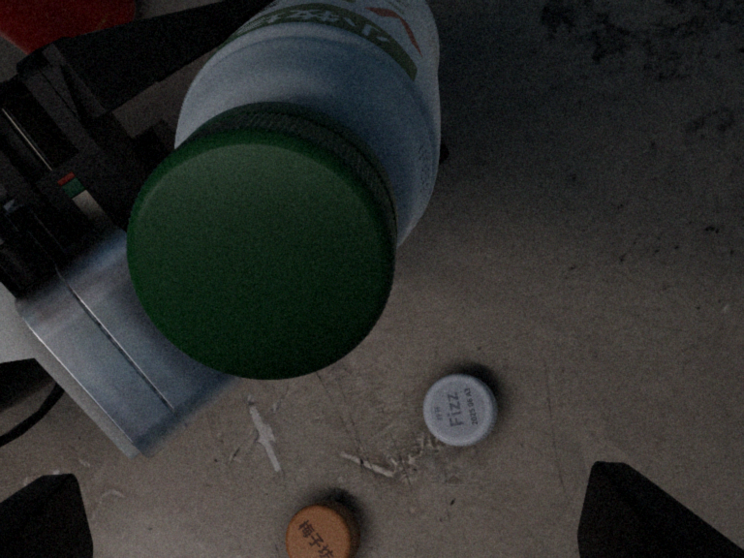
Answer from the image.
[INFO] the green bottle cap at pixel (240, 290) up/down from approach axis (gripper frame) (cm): up by 2
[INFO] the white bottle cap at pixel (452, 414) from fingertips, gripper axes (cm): right by 4, then down by 13, then forward by 18
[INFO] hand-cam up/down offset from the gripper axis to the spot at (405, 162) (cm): up by 3
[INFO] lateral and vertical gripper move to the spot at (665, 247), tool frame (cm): right by 13, then down by 7
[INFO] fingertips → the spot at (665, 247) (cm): 26
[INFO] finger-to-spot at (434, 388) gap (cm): 23
